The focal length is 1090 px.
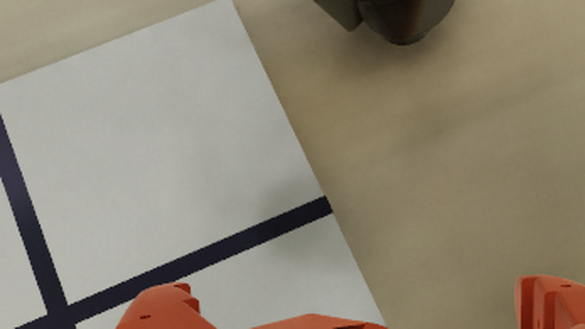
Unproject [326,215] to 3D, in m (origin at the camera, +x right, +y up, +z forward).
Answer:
(0.007, -0.011, 0.235)

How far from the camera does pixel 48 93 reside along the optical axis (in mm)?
255

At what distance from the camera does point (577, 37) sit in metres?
0.251

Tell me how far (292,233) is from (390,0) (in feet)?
0.178

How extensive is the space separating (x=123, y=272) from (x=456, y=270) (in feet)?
0.231

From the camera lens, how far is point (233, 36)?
10.12 inches

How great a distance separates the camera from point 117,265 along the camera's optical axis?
0.771ft

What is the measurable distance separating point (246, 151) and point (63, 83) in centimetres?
4.7

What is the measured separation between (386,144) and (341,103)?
15 millimetres

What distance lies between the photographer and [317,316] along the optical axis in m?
0.117

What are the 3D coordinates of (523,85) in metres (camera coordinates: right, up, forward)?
(0.053, 0.018, 0.247)

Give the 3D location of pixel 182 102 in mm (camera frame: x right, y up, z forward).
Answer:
(-25, 14, 251)

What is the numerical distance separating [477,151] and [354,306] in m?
0.046

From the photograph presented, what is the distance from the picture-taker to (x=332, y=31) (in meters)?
0.258

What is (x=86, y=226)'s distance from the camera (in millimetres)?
240

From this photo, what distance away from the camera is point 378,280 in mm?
231

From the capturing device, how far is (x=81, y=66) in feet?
0.843
